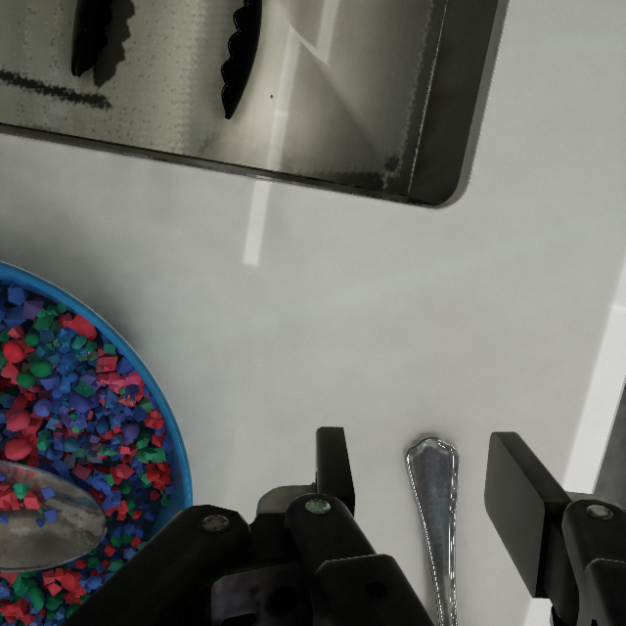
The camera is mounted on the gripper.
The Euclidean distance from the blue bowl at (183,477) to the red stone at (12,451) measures 6.7 centimetres.
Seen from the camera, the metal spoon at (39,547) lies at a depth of 25.1 centimetres.
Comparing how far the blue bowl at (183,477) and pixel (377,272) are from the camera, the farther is pixel (377,272).
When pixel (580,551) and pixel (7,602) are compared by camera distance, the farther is pixel (7,602).
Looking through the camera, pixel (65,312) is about 24.0 centimetres away.
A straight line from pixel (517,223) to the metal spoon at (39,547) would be 23.0 centimetres long.
